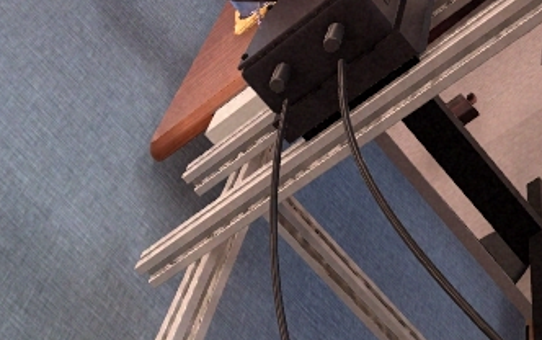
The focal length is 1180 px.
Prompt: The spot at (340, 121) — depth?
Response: I'd estimate 68.7 cm.

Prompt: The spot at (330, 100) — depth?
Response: I'd estimate 68.2 cm.

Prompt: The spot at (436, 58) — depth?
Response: I'd estimate 65.5 cm.

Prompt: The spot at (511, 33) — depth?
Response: I'd estimate 64.0 cm.

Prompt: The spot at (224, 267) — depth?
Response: I'd estimate 75.2 cm.

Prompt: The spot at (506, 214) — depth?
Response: I'd estimate 160.6 cm.

